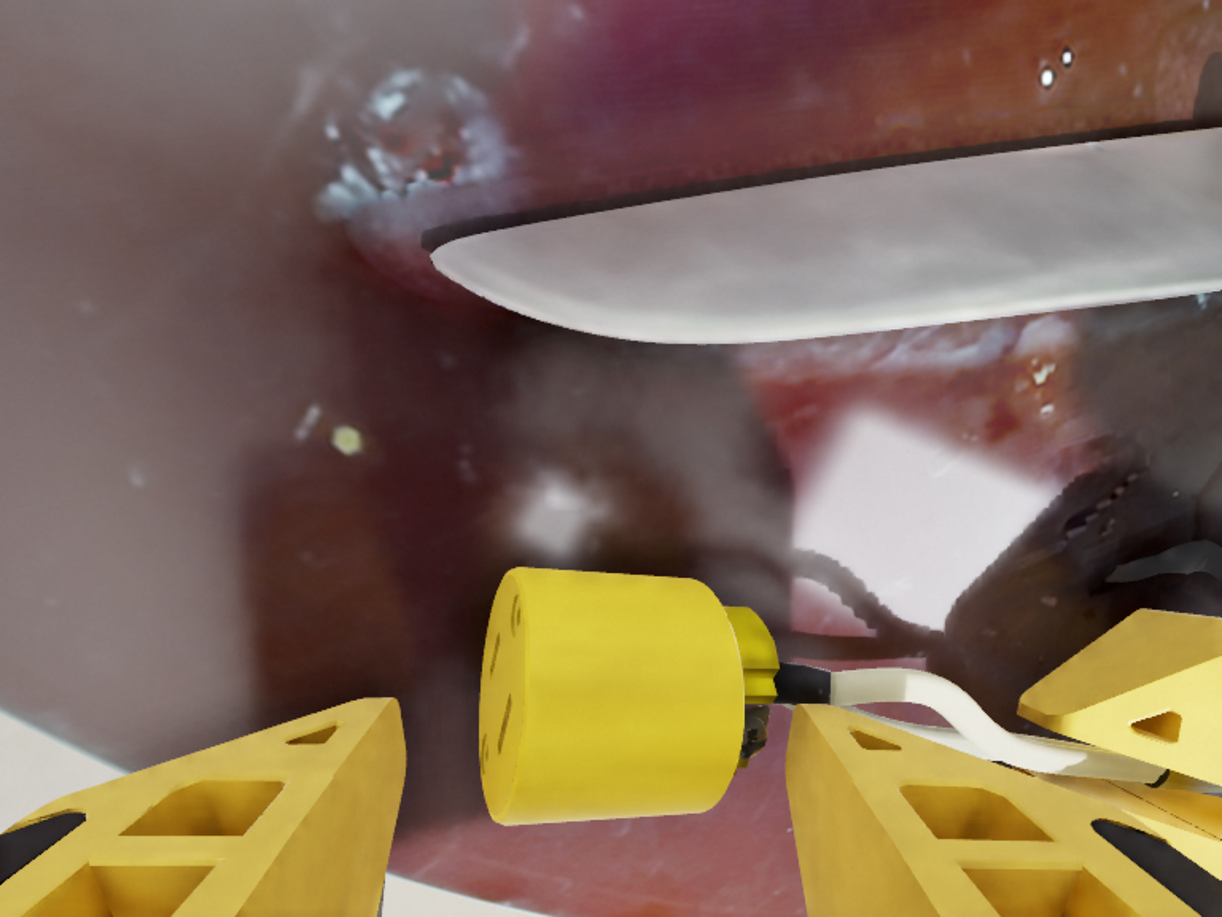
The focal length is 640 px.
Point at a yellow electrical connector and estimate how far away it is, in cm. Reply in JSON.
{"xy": [586, 666], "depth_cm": 7.4}
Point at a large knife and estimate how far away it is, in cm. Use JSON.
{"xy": [794, 247], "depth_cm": 8.6}
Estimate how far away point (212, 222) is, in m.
0.079
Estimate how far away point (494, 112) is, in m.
0.084
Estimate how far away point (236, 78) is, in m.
0.076
